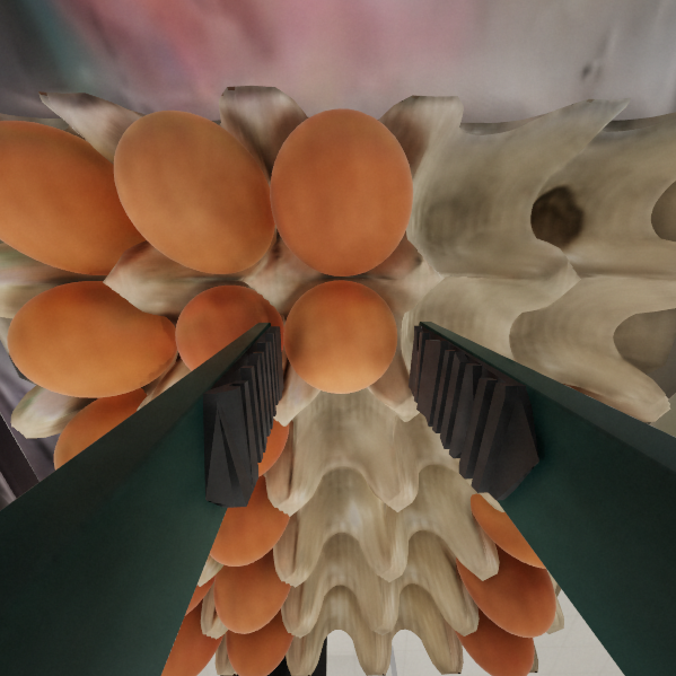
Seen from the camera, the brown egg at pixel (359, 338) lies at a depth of 7cm.
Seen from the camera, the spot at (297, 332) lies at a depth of 8cm.
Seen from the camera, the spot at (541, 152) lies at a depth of 8cm.
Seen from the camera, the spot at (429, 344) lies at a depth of 6cm.
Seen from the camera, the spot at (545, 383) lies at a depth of 4cm.
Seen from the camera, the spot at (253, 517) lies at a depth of 10cm.
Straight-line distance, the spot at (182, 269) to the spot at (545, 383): 11cm.
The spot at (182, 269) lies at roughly 9cm from the camera.
